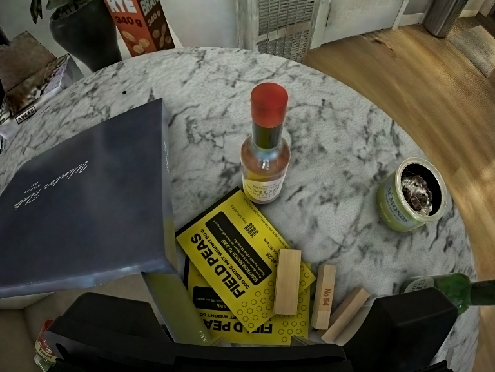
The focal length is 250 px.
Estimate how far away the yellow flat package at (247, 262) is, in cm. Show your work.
Real size ~ 13.5 cm
Edges: (205, 209), (274, 296)
Size in the image = sqrt((274 - 205)**2 + (296 - 209)**2) = 111 px
Distance from the camera = focal length * real size / size in the image = 250 * 13.5 / 111 = 30.4 cm
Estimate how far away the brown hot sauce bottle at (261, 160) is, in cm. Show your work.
Real size ~ 4.5 cm
Edges: (240, 159), (288, 163)
Size in the image = sqrt((288 - 240)**2 + (163 - 159)**2) = 48 px
Distance from the camera = focal length * real size / size in the image = 250 * 4.5 / 48 = 23.4 cm
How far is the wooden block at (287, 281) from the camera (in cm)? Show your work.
Real size ~ 2.6 cm
Edges: (275, 280), (299, 282)
Size in the image = sqrt((299 - 275)**2 + (282 - 280)**2) = 24 px
Distance from the camera = focal length * real size / size in the image = 250 * 2.6 / 24 = 27.1 cm
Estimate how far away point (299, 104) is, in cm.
37.2
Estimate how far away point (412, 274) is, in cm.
27.4
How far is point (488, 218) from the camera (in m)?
1.020
